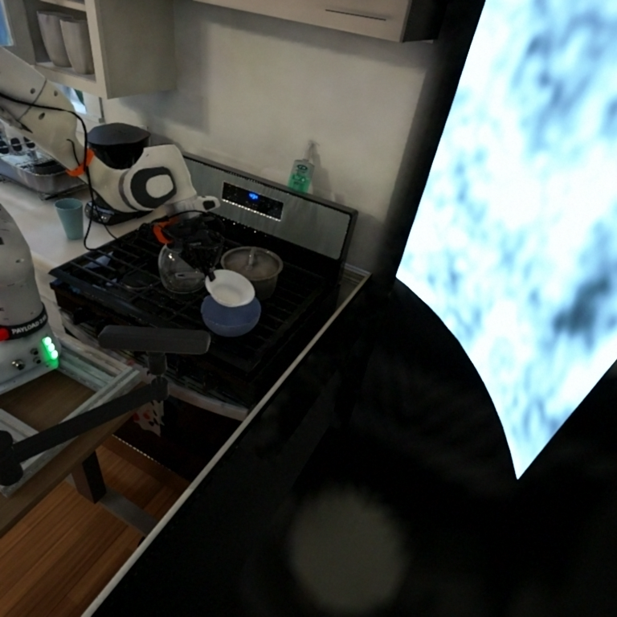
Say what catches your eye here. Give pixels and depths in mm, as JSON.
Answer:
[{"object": "green bottle", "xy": [304, 174], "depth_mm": 1454}, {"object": "teal cup", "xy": [75, 218], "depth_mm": 1493}, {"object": "steel dish rack", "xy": [22, 178], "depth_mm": 1703}, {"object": "white bowl", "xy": [235, 291], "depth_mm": 1201}]

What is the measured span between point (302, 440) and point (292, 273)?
669mm

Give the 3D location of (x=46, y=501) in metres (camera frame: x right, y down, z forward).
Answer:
(-1.041, 0.767, 1.693)

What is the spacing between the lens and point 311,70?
1.351 meters

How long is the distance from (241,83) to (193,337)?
1142 millimetres

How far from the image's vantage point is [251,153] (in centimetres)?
160.4

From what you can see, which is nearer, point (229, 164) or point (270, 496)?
point (270, 496)

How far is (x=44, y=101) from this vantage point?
0.754 meters

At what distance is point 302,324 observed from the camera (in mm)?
1366

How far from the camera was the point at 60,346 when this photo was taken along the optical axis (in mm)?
1152

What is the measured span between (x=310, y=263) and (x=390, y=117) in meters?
0.551

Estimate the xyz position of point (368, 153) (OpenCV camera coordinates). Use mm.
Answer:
(196, -509, 1398)

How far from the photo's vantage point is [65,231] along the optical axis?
1.529m

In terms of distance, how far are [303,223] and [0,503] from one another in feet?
3.639

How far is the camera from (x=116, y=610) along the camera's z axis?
746 mm

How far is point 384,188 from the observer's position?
1.432 m

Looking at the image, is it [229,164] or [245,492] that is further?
[229,164]

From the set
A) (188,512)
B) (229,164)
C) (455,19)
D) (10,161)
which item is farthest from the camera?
(10,161)
